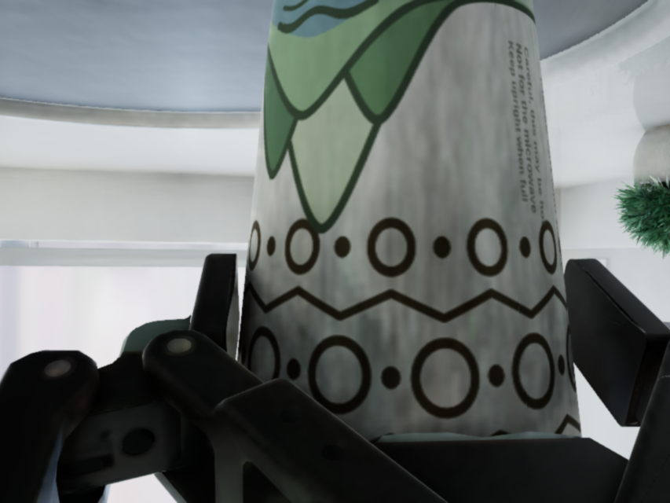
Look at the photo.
Give the depth of the spot at x=43, y=81 relative to the camera. [mm] 392
The spot at x=2, y=20 or the spot at x=612, y=343: which one is nearer the camera? spot at x=612, y=343
What's the distance between the spot at x=43, y=81 and the spot at x=2, y=20 (mm)? 106
